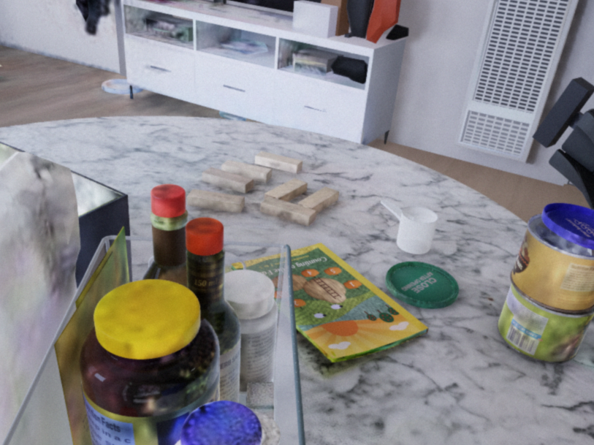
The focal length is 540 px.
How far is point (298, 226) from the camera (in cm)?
73.7
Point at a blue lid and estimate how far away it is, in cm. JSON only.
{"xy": [571, 226], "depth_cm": 52.7}
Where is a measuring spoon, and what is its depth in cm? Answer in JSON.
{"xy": [423, 226], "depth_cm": 68.1}
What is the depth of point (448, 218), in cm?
80.6
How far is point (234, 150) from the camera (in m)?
0.94
